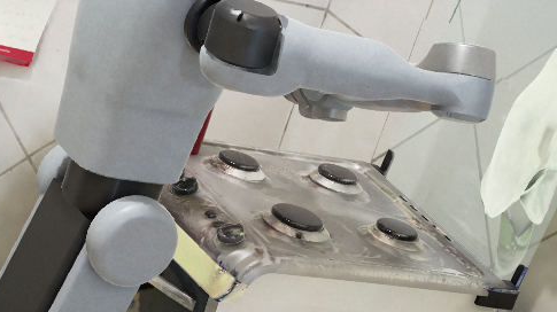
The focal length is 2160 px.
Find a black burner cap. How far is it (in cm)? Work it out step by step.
Location: (254, 165)
Opposite edges: (219, 154), (259, 167)
Size in the image = √((259 - 219)² + (167 - 154)²) = 42 px
True size ≈ 7.4 cm
Distance from the camera = focal length × true size / size in the image = 2160 × 7.4 / 42 = 380.6 cm
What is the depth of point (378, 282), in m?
3.60
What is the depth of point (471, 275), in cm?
374.6
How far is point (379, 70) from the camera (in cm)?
310.5
